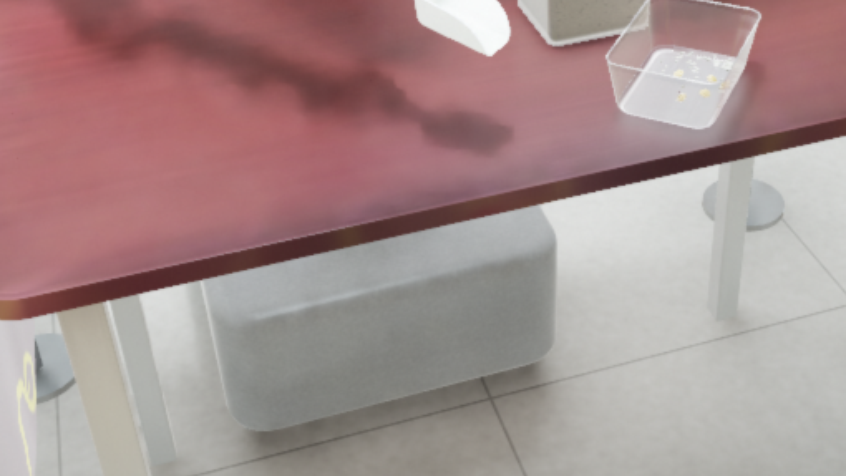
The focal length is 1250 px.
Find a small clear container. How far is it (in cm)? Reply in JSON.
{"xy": [680, 20], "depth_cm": 115.3}
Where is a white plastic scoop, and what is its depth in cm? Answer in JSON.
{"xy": [485, 19], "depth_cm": 102.5}
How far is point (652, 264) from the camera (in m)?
2.047
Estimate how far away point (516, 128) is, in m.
1.067
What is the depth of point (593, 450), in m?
1.721
